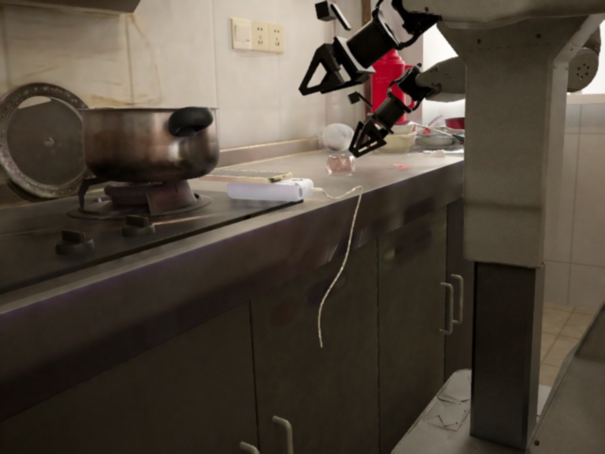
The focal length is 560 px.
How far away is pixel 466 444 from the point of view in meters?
1.236

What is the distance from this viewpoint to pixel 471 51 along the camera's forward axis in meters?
1.066

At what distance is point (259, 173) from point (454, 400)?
80.0 centimetres

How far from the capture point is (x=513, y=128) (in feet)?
3.457

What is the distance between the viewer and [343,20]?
92.3 cm

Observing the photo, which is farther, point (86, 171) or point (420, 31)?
point (86, 171)

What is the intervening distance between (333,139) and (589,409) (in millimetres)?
1198

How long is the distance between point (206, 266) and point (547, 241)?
0.714 meters

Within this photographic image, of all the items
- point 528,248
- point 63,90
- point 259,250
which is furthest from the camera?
point 63,90

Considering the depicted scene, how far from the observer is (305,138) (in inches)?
77.69

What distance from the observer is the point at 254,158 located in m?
1.738

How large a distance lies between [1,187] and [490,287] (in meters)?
0.999

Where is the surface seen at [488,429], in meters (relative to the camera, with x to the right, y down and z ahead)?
(0.411, 0.447, 1.243)

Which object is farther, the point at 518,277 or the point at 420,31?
the point at 518,277

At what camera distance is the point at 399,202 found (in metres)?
1.240

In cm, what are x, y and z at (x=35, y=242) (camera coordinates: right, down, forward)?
(-36.6, 2.1, 77.2)

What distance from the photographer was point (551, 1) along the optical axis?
0.782m
